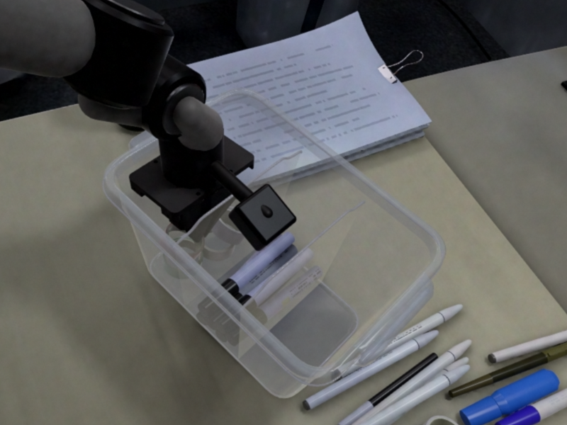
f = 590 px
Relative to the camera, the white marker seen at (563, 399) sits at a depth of 61.0 centimeters.
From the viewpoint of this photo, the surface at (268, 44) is 85.6 centimeters away.
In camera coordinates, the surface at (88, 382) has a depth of 55.4 centimeters.
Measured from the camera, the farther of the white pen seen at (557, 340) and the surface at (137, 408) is the white pen seen at (557, 340).
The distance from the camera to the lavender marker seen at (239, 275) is 60.5 centimeters.
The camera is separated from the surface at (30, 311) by 58.5 centimeters.
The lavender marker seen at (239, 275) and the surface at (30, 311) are 21.6 centimeters apart.
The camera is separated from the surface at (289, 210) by 49.9 centimeters.
